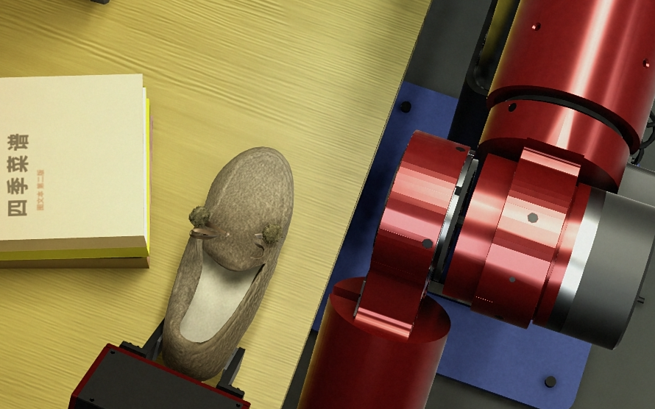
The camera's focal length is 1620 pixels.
> Which has the lower depth value, pixel (307, 393) or the brown slipper near (262, 182)?
pixel (307, 393)
> What's the z-distance of pixel (215, 304) from the camera? In m, please. Roughly is fine.
approx. 1.6 metres
> Say the depth of the dark book near (132, 264). In m, please. Roughly is fine.
approx. 1.7 metres
> Estimate depth: pixel (543, 270). In m, please. Roughly is fine.
approx. 1.0 metres
